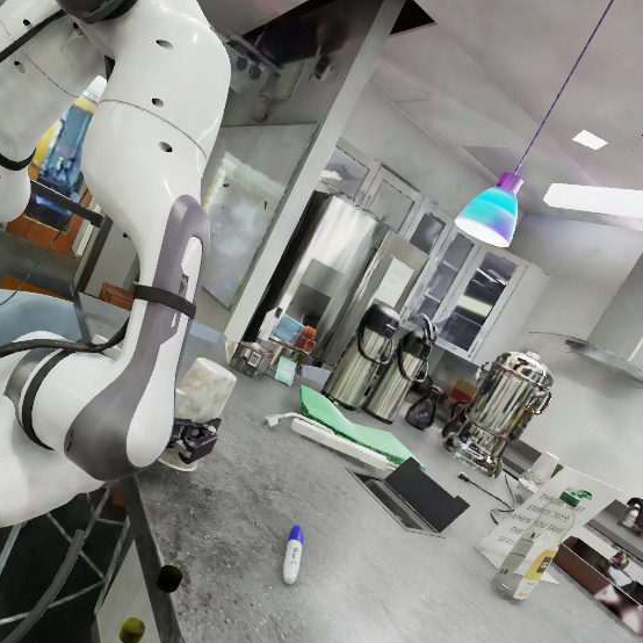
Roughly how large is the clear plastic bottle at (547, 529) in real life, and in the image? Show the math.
Physical span ≈ 22.8 cm
Edges: (502, 598), (573, 492)
Apparent span = √((573 - 502)² + (598 - 492)²) = 128 px
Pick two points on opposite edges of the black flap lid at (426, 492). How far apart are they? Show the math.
Physical span ≈ 8.1 cm
Edges: (412, 508), (436, 482)
Apparent span = √((436 - 412)² + (508 - 482)²) = 35 px
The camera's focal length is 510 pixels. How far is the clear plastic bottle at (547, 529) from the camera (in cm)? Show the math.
Depth = focal length × physical span / apparent span = 510 × 22.8 / 128 = 90.8 cm
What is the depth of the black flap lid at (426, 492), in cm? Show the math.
Depth = focal length × physical span / apparent span = 510 × 8.1 / 35 = 118.0 cm
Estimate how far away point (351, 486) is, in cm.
109.7
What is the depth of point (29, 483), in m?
0.460
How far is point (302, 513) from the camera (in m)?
0.861
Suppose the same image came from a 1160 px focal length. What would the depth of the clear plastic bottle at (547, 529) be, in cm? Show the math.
Depth = focal length × physical span / apparent span = 1160 × 22.8 / 128 = 206.6 cm
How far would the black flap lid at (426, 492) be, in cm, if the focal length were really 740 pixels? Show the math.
Depth = focal length × physical span / apparent span = 740 × 8.1 / 35 = 171.3 cm
